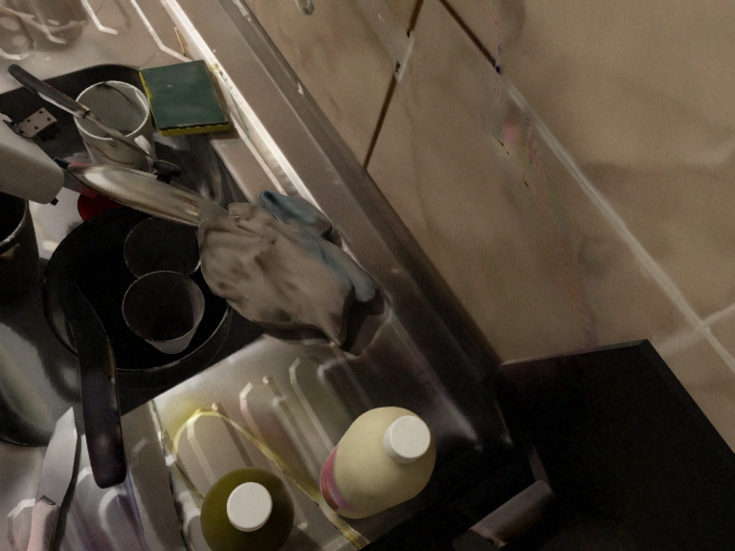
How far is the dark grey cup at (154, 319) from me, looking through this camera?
809 mm
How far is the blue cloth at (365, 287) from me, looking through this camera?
774 mm
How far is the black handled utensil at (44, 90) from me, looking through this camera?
820 mm
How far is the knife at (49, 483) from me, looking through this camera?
644 mm
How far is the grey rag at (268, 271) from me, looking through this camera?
736 mm
